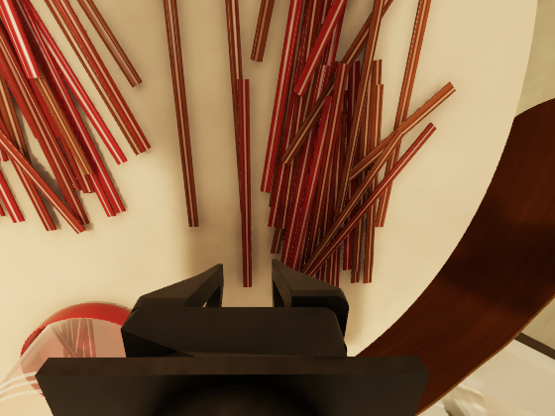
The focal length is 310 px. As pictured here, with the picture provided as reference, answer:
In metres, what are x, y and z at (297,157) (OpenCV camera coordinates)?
(0.011, -0.028, 0.179)

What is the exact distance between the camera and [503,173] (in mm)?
425

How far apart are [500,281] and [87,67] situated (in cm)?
48.8

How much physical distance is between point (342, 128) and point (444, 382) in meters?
0.406

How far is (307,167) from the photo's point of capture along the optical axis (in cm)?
18.0

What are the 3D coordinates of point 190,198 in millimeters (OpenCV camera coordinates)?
(-52, -5, 180)

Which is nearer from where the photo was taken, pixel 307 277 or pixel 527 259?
pixel 307 277

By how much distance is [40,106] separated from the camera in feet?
0.482

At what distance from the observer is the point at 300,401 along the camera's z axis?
8.0 centimetres

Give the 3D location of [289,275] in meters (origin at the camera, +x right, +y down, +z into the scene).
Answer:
(0.005, 0.030, 0.129)

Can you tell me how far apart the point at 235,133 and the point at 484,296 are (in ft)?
1.374

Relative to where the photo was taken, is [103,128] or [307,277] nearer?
[307,277]

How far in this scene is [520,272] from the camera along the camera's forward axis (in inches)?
15.45

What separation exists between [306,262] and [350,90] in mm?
103

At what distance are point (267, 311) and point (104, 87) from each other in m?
0.136

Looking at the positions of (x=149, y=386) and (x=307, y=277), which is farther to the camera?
(x=307, y=277)

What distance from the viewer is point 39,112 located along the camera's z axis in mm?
148

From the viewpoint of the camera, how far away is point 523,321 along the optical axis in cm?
37.6

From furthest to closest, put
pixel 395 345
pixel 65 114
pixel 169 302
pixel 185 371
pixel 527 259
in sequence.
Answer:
pixel 395 345, pixel 527 259, pixel 65 114, pixel 169 302, pixel 185 371

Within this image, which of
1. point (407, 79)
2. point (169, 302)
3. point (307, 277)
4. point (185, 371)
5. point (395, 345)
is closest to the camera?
point (185, 371)

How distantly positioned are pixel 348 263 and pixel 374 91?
107 mm

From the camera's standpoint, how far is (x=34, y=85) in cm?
14.4

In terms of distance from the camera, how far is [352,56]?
165 millimetres
